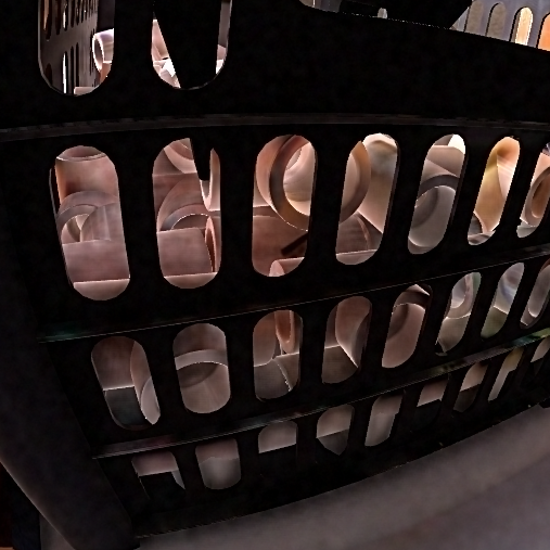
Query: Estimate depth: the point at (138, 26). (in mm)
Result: 66
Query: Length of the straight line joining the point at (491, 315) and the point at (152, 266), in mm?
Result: 147
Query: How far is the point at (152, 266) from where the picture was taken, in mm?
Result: 94
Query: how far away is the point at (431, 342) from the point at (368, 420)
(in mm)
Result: 38
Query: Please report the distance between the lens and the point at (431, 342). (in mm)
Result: 140
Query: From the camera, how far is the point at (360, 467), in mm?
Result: 166
